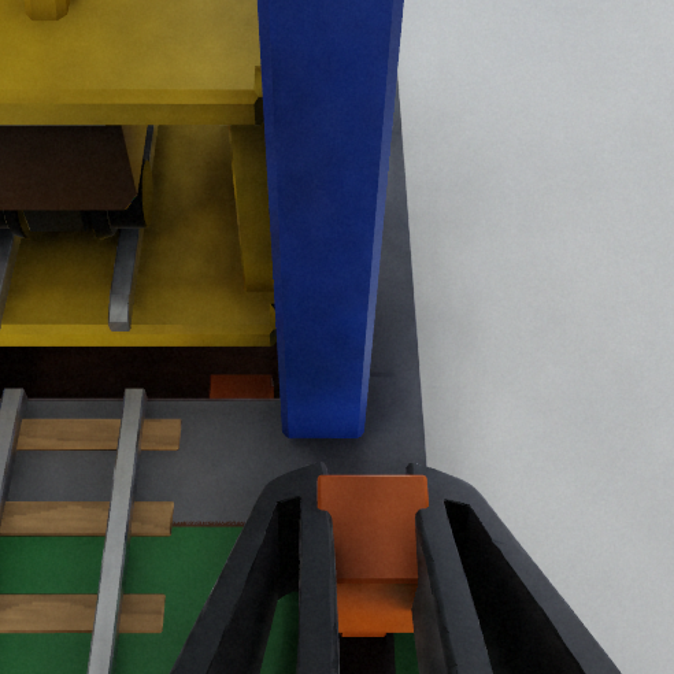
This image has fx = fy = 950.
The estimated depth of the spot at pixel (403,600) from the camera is 10 cm.
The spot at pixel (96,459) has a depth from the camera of 14 cm.
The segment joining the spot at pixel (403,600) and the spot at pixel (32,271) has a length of 7 cm.
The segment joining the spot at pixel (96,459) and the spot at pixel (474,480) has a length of 9 cm.
